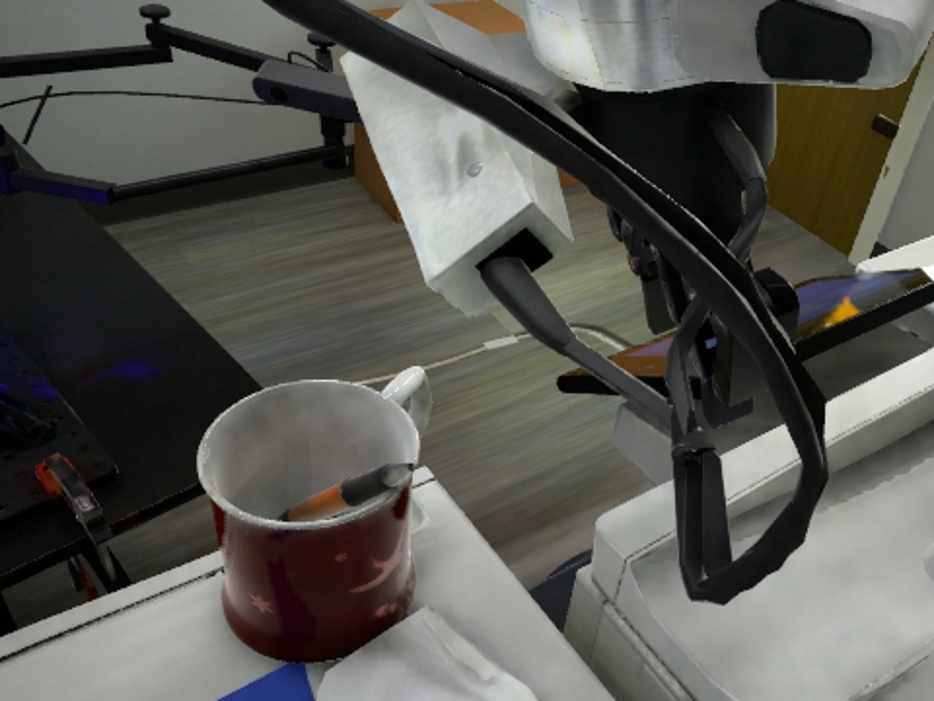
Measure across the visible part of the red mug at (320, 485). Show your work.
Physical size ≈ 12.9 cm
Edge pixels: (307, 379), (342, 658)
Apparent size = sqrt((342 - 307)^2 + (658 - 379)^2) = 281 px
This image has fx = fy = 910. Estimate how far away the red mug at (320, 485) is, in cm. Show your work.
Distance = focal length * physical size / apparent size = 910 * 12.9 / 281 = 41.8 cm
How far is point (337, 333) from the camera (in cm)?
215.9
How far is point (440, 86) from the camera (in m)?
0.128
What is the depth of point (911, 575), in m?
0.471
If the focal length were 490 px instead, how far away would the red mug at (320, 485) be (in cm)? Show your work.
Distance = focal length * physical size / apparent size = 490 * 12.9 / 281 = 22.5 cm
